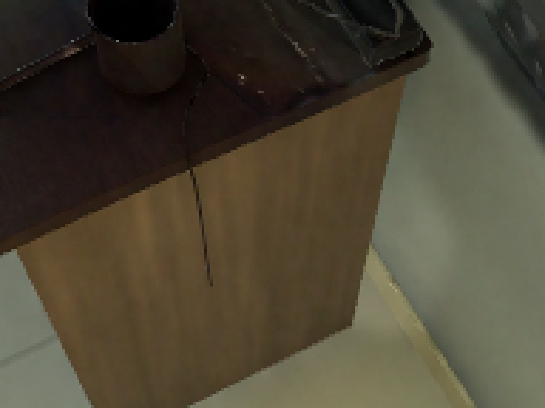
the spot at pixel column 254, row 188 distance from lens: 1.1 meters
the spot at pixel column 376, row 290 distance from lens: 1.7 meters
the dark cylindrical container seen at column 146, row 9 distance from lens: 1.0 meters
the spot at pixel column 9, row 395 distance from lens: 1.6 meters
